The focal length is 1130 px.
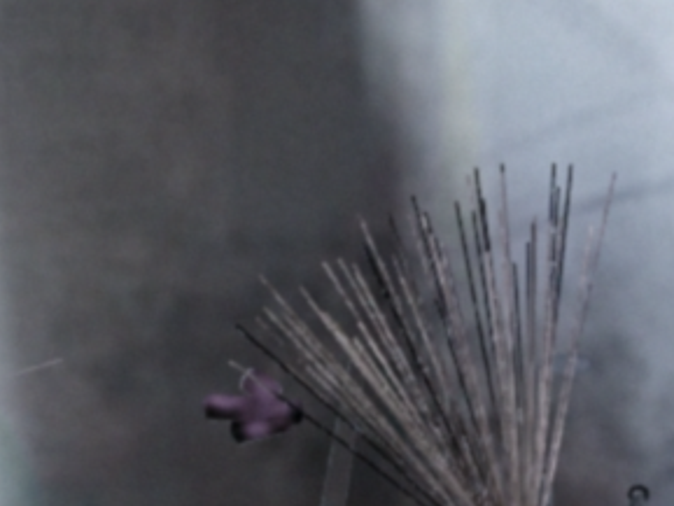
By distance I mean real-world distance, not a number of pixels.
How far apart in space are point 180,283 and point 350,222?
0.077ft

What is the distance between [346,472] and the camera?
144 millimetres

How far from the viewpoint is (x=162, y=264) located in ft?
0.484

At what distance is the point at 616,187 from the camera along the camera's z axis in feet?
0.428

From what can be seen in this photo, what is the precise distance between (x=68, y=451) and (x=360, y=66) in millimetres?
66

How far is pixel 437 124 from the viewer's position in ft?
0.438

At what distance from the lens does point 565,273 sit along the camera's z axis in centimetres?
13.5

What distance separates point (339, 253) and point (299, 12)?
0.029 meters

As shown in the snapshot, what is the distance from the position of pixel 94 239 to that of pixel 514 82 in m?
0.056

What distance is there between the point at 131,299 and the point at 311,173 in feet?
0.096

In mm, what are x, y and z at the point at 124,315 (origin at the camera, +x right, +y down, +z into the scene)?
(-26, 8, 151)

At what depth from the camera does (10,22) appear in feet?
0.467

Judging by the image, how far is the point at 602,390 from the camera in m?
0.139

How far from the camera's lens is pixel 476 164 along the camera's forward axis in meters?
0.134

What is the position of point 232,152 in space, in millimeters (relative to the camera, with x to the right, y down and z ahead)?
(-12, -12, 141)

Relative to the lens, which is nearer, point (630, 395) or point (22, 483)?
point (630, 395)

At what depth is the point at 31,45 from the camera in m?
0.143

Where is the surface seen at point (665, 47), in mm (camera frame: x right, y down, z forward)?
(37, -24, 124)
